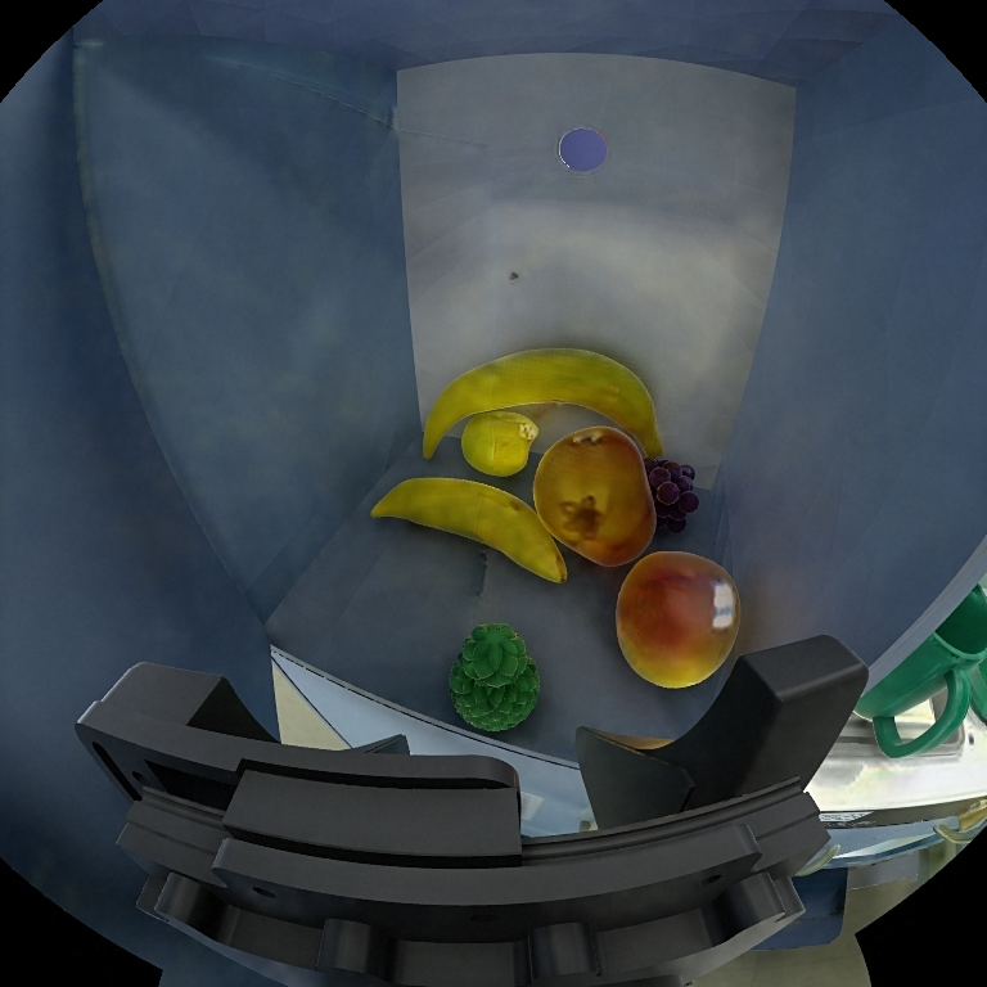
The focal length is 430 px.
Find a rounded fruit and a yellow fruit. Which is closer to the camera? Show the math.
Rounded fruit: at (585, 487), depth ≈ 22.7 cm
Yellow fruit: at (503, 523), depth ≈ 25.8 cm
Depths: 22.7 < 25.8
Closer to the camera: rounded fruit
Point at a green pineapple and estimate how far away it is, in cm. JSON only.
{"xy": [481, 674], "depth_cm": 15.7}
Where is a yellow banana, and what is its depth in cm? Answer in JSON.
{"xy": [594, 370], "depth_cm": 27.1}
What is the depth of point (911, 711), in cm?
18.5
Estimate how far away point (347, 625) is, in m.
0.238
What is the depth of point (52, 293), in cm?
6.5
